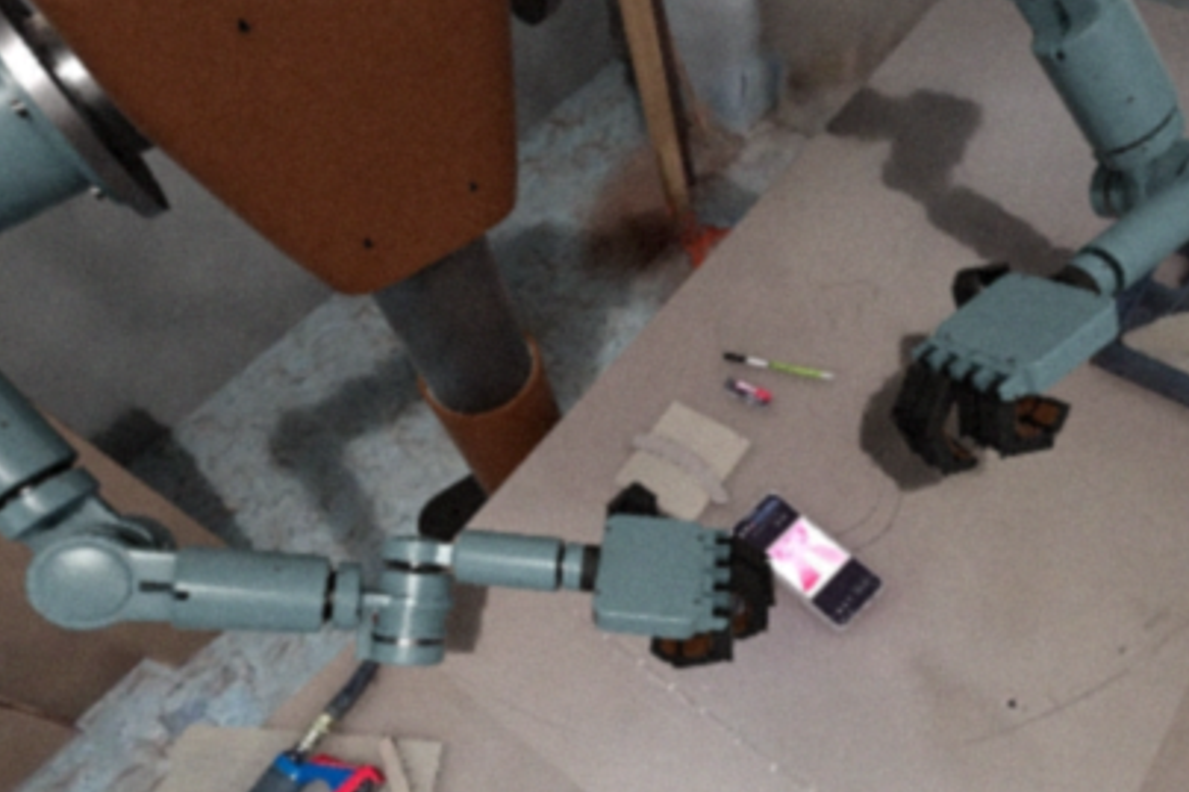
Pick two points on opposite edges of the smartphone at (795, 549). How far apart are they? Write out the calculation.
Real span ~ 16.0 cm
Opposite edges: (750, 509), (864, 609)
Span in the image = sqrt((864 - 750)**2 + (609 - 509)**2) = 152 px
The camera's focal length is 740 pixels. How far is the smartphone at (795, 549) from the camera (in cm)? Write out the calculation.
Distance from the camera = focal length * real span / span in the image = 740 * 16.0 / 152 = 77.9 cm
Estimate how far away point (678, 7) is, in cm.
201.9
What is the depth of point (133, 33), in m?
0.427
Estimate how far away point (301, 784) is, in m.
0.757
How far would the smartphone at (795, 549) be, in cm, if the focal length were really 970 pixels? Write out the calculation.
Distance from the camera = focal length * real span / span in the image = 970 * 16.0 / 152 = 102.1 cm
